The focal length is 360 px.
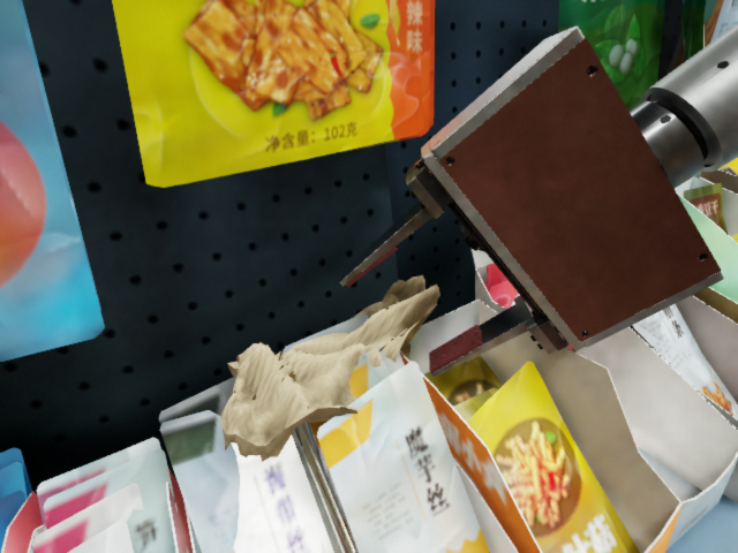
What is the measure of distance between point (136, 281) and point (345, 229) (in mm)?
149

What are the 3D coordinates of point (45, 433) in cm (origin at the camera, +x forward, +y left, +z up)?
(23.0, 20.4, -9.9)

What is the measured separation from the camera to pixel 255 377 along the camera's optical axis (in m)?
0.204

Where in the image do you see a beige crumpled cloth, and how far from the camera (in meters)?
[290,398], 0.187 meters

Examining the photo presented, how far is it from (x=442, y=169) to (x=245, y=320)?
18.2 cm

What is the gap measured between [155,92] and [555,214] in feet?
0.644

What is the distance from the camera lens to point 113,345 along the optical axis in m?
0.234

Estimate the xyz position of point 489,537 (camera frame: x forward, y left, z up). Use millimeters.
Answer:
(207, -68, -148)

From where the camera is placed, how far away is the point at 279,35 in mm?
178

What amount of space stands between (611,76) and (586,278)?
9.73 inches

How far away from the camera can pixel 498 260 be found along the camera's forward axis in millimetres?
211

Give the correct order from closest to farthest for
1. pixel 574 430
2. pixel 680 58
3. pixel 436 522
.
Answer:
pixel 436 522 → pixel 574 430 → pixel 680 58

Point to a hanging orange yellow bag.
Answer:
(412, 33)

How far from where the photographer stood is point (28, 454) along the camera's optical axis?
0.749ft

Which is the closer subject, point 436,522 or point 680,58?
point 436,522

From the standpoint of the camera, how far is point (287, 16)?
0.587ft

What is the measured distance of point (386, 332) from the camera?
0.774 ft

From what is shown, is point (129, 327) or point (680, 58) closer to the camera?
point (129, 327)

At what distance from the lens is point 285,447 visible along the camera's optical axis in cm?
21.5

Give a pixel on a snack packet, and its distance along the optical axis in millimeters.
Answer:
(149, 466), 210 millimeters
